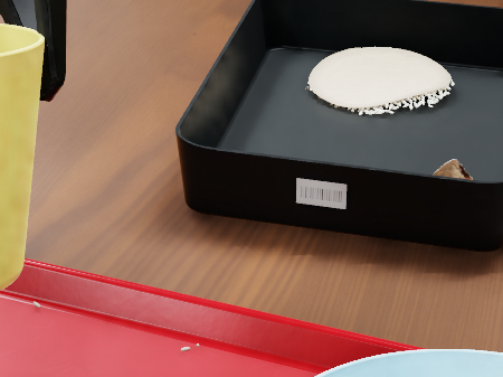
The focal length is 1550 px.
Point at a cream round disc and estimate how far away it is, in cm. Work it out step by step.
Location: (402, 81)
Edges: (308, 81), (452, 81)
Span in pixels = 452 - 308 = 144 px
Physical span ~ 9.0 cm
Distance = focal length * physical span / span in pixels = 1550 * 9.0 / 144 = 96.9 cm
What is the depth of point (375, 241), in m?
0.809
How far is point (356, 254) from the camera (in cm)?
79.6
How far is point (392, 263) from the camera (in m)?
0.787
